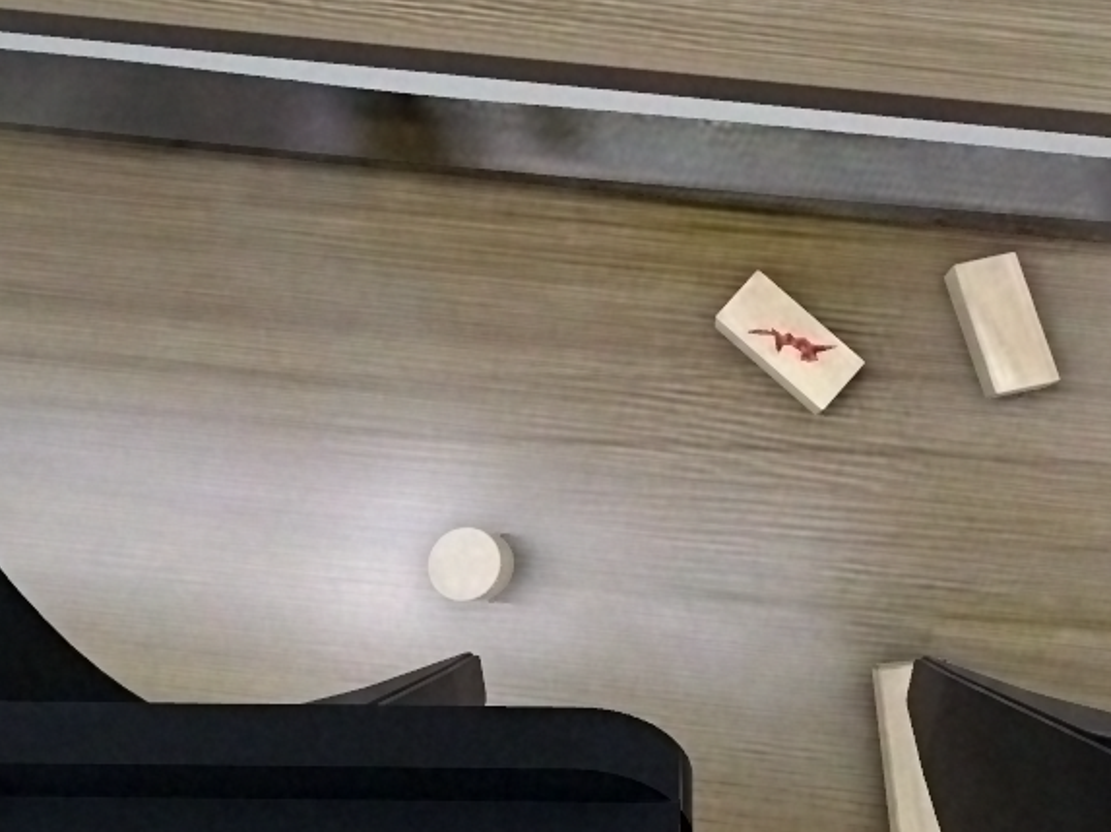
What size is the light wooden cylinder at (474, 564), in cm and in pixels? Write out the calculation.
Actual size ≈ 3.5 cm
Opposite edges: (428, 564), (513, 564)
Size in pixels = 513 − 428 = 85 px
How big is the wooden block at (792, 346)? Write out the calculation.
Actual size ≈ 6.2 cm
Opposite edges: (735, 296), (841, 389)
Size in pixels = √((841 − 735)² + (389 − 296)²) = 141 px
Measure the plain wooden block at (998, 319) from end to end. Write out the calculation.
Actual size ≈ 6.2 cm
Opposite edges: (978, 260), (1023, 391)
Size in pixels = √((1023 − 978)² + (391 − 260)²) = 139 px
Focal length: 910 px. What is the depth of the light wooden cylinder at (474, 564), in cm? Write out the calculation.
Distance = focal length × actual size ÷ size in pixels = 910 × 3.5 ÷ 85 = 37.5 cm
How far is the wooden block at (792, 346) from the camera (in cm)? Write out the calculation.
Distance = focal length × actual size ÷ size in pixels = 910 × 6.2 ÷ 141 = 40.0 cm
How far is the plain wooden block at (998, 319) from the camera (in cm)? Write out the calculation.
Distance = focal length × actual size ÷ size in pixels = 910 × 6.2 ÷ 139 = 40.6 cm
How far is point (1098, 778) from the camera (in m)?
0.090
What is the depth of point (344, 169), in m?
0.430
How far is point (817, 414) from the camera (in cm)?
40.1
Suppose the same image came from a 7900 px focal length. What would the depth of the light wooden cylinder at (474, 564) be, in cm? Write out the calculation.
Distance = focal length × actual size ÷ size in pixels = 7900 × 3.5 ÷ 85 = 325.3 cm
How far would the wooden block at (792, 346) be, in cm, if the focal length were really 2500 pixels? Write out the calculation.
Distance = focal length × actual size ÷ size in pixels = 2500 × 6.2 ÷ 141 = 109.9 cm
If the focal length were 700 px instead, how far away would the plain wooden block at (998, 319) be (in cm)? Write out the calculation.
Distance = focal length × actual size ÷ size in pixels = 700 × 6.2 ÷ 139 = 31.2 cm
